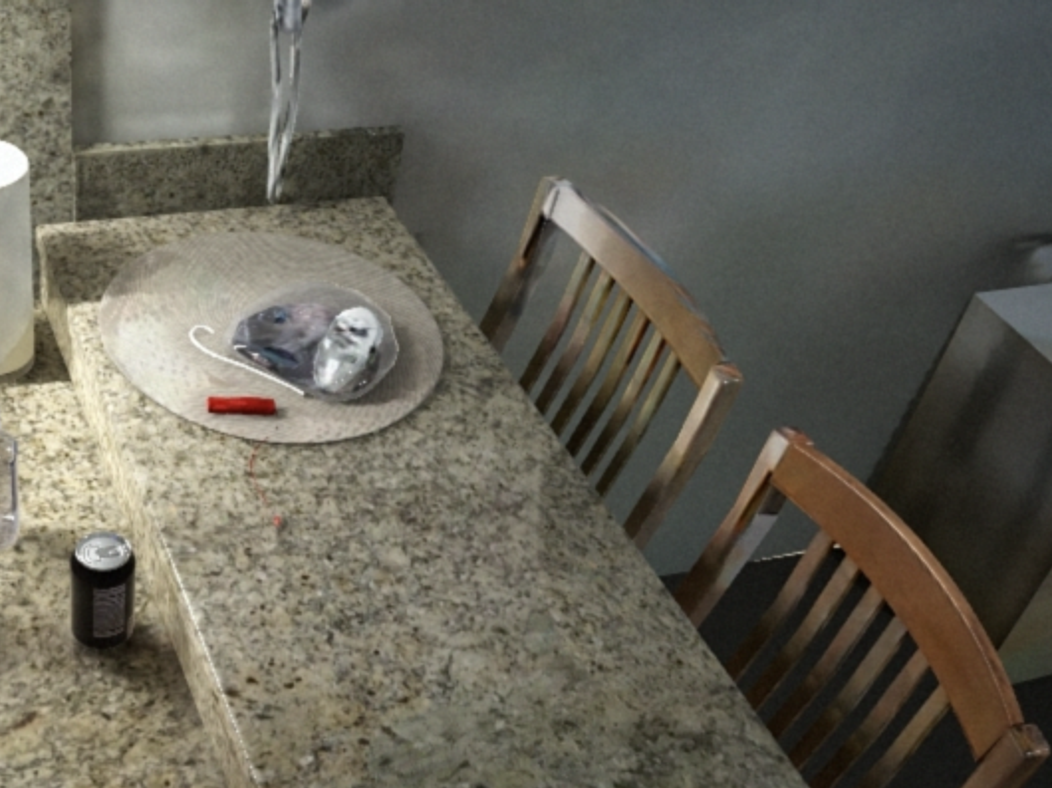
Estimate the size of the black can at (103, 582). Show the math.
True span: about 12.5 cm
Opposite edges: (103, 531), (103, 649)
Span in pixels = 649 - 531 = 118 px
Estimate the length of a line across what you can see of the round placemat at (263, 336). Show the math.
True span: about 42.3 cm
Opposite edges: (99, 309), (442, 366)
Span in pixels = sqrt((442 - 99)^2 + (366 - 309)^2) = 348 px
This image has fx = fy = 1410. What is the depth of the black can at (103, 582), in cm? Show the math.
Distance from the camera = focal length * true span / span in pixels = 1410 * 12.5 / 118 = 149.4 cm
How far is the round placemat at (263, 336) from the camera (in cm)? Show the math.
Distance from the camera = focal length * true span / span in pixels = 1410 * 42.3 / 348 = 171.4 cm
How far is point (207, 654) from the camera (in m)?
1.351
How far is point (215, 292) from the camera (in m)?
1.779
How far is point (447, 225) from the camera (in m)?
2.126
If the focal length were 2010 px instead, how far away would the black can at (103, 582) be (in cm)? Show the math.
Distance from the camera = focal length * true span / span in pixels = 2010 * 12.5 / 118 = 212.9 cm
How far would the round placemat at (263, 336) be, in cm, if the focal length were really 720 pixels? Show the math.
Distance from the camera = focal length * true span / span in pixels = 720 * 42.3 / 348 = 87.5 cm
